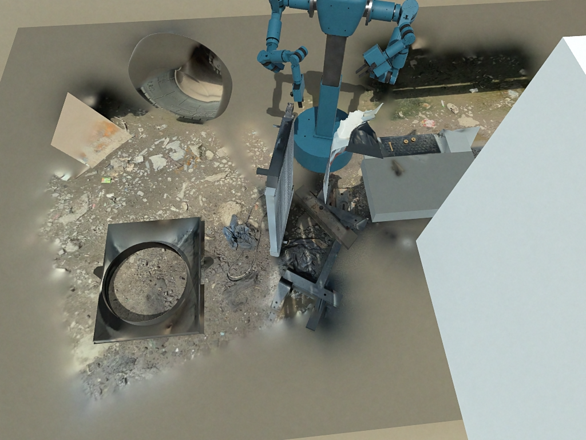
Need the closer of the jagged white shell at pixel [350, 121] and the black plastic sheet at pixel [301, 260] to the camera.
jagged white shell
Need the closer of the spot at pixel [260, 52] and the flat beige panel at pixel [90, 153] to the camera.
spot at pixel [260, 52]
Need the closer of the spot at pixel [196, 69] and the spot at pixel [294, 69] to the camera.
spot at pixel [294, 69]
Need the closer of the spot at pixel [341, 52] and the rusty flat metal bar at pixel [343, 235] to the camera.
spot at pixel [341, 52]
